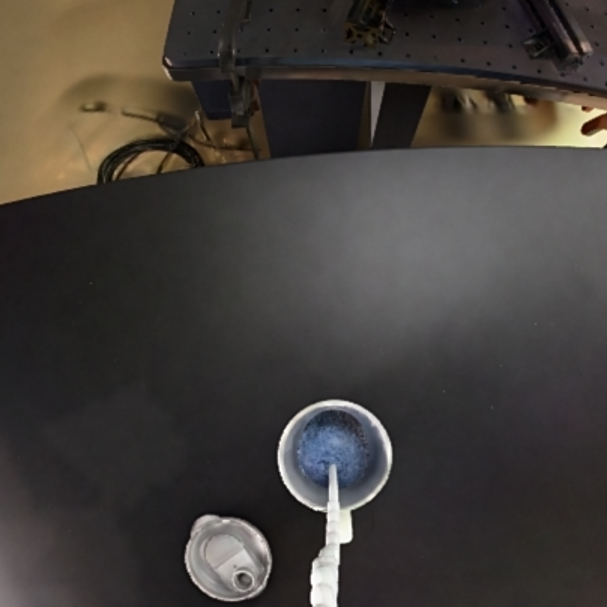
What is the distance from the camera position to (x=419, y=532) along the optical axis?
1.561 ft

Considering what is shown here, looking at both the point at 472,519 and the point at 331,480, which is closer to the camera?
the point at 331,480

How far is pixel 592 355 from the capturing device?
0.50 meters

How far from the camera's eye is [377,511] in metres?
0.48

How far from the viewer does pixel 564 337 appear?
50.1 centimetres

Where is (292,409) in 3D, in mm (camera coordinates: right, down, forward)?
(-11, 104, 500)

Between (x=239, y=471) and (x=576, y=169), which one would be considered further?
(x=576, y=169)

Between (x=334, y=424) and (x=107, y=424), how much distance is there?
247 millimetres

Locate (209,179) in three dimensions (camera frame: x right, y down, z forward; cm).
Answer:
(-10.1, -13.3, 54.1)

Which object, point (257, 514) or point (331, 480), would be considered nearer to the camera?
point (331, 480)

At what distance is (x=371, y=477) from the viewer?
15.54 inches

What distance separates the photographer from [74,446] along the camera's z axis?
19.75 inches

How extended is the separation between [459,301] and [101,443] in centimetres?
39.9

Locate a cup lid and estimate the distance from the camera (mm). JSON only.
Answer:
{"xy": [212, 555], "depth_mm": 470}

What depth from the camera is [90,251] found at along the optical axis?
53.4 cm

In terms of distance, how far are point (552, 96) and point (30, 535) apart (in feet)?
2.58

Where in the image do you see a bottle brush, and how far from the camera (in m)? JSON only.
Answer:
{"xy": [337, 459], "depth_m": 0.402}

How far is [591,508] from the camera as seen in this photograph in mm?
470

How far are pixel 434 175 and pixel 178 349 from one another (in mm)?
325
